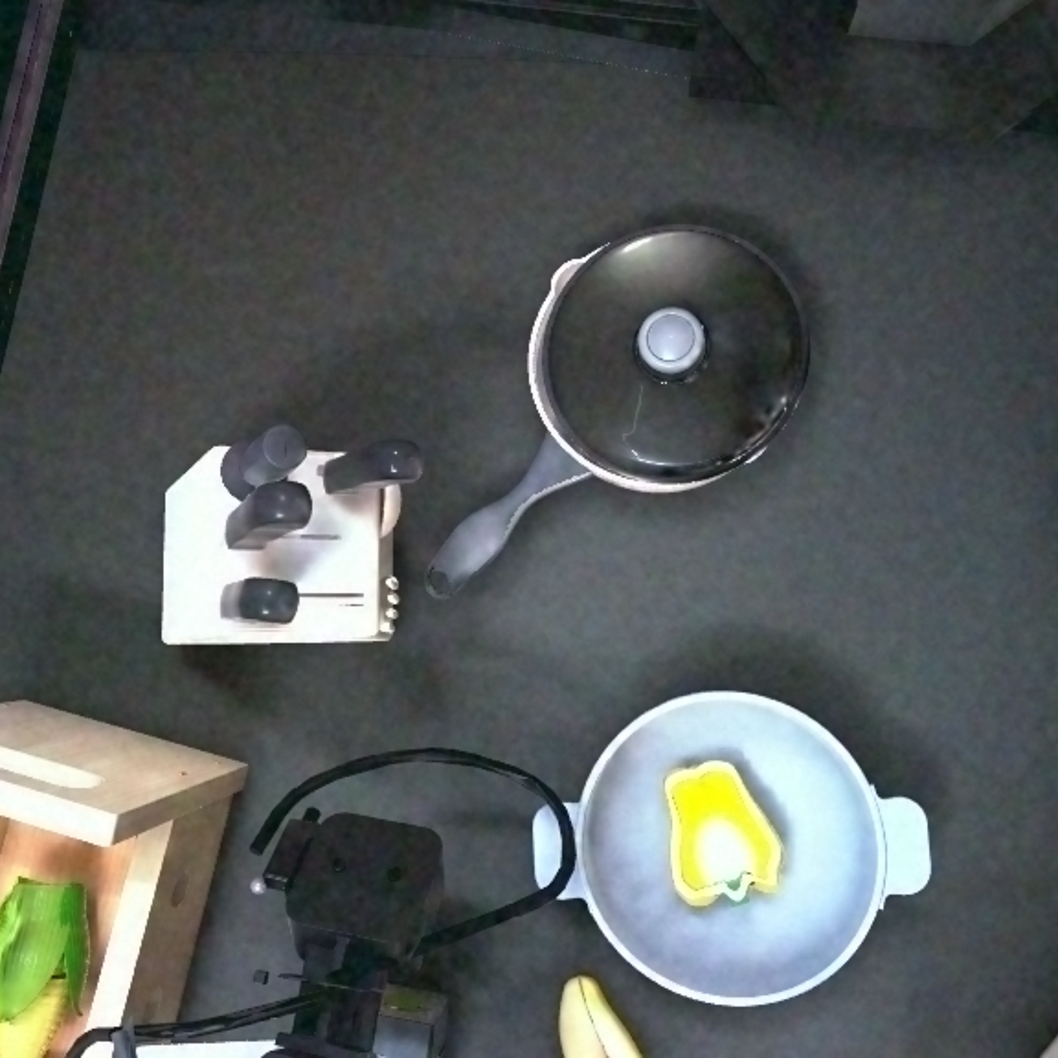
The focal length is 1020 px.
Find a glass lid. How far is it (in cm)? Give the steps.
Pixel: (709, 359)
Edge pixels: (580, 449), (771, 259)
Size in pixels = √((771 - 580)² + (449 - 259)²) = 269 px
Actual size ≈ 11.6 cm
Depth = focal length · actual size / size in pixels = 1020 · 11.6 / 269 = 44.0 cm
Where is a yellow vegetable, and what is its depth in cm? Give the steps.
Pixel: (702, 844)
Edge pixels: (719, 760), (730, 901)
Size in pixels = √((730 - 719)² + (901 - 760)²) = 141 px
Actual size ≈ 5.8 cm
Depth = focal length · actual size / size in pixels = 1020 · 5.8 / 141 = 42.0 cm
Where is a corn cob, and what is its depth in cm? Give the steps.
Pixel: (81, 950)
Edge pixels: (70, 883), (80, 1017)
Size in pixels = √((80 - 70)² + (1017 - 883)²) = 134 px
Actual size ≈ 6.0 cm
Depth = focal length · actual size / size in pixels = 1020 · 6.0 / 134 = 45.7 cm
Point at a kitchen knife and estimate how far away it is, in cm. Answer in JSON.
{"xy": [261, 526], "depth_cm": 32.8}
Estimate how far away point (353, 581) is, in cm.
38.5
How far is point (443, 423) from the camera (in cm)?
49.8
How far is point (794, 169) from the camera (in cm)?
48.8
